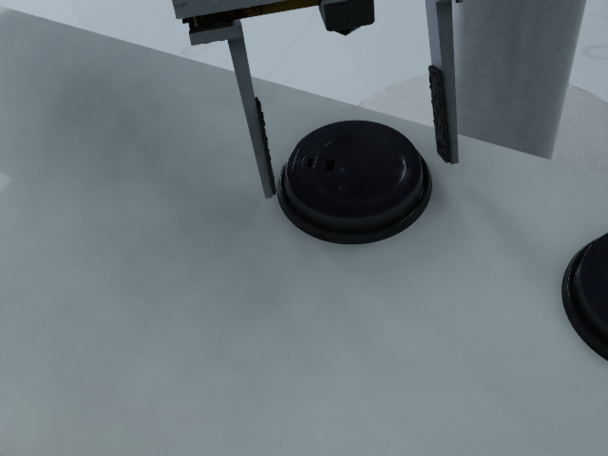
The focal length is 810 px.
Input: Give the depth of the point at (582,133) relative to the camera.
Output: Around 1.212 meters.
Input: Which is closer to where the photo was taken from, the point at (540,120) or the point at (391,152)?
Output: The point at (391,152).
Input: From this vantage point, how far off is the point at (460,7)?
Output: Around 0.884 meters.
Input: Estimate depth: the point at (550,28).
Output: Around 0.867 meters.
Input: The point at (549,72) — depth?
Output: Around 0.919 meters.
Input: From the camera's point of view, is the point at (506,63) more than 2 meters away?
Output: No.
